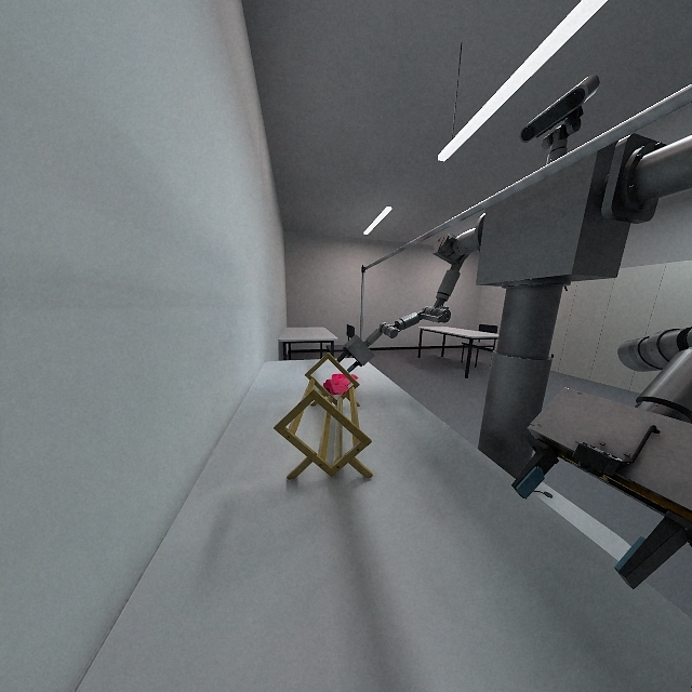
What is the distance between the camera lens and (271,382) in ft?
3.881

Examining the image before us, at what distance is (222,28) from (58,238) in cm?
128.1

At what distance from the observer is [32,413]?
208 millimetres

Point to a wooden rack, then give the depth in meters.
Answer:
(280, 428), 0.496 meters

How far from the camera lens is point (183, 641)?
26.9 centimetres

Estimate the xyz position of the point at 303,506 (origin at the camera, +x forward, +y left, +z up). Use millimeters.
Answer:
(453, 94, -354)

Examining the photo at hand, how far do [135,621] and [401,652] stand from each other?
0.364 metres

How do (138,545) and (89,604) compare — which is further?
(138,545)

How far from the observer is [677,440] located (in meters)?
0.204

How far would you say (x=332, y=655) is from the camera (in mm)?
260

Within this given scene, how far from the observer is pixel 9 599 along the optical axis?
18.8 centimetres

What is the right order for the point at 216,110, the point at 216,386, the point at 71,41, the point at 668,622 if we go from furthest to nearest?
1. the point at 216,110
2. the point at 216,386
3. the point at 668,622
4. the point at 71,41

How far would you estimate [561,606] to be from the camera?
12.12 inches

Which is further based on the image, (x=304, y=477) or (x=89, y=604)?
(x=304, y=477)

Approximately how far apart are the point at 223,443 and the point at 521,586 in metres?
0.748

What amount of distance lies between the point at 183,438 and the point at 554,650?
701mm

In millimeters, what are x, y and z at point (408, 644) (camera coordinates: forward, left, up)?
(270, -82, -393)

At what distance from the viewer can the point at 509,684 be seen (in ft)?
0.795
